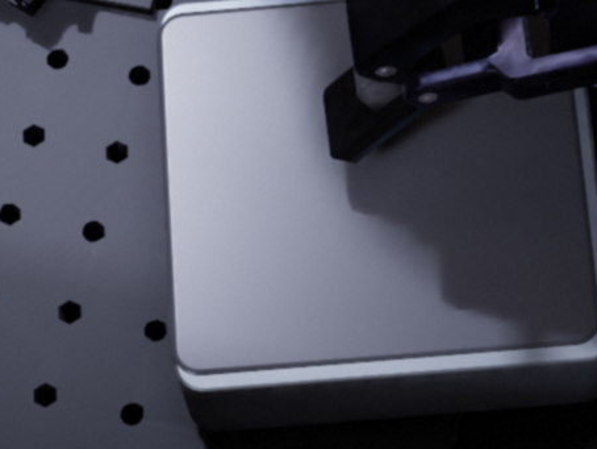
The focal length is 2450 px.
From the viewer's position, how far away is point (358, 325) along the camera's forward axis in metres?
0.648

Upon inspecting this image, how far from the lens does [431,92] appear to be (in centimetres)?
61.4

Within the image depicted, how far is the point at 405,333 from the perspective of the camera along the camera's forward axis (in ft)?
2.120

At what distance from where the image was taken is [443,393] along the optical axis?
2.157ft

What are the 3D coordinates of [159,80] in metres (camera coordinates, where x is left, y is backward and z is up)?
(0.039, -0.680, 0.040)

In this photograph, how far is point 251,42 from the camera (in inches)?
26.83

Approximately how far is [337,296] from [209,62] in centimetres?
7.9

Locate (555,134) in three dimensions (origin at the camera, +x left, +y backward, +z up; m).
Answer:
(-0.070, -0.665, 0.024)

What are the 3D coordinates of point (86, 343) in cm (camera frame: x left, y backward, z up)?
(6.0, -69.2, -3.3)

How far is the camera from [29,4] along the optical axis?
0.724 metres

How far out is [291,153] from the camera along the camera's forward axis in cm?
66.8

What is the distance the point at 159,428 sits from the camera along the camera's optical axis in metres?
0.681

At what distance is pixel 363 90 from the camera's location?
623 millimetres
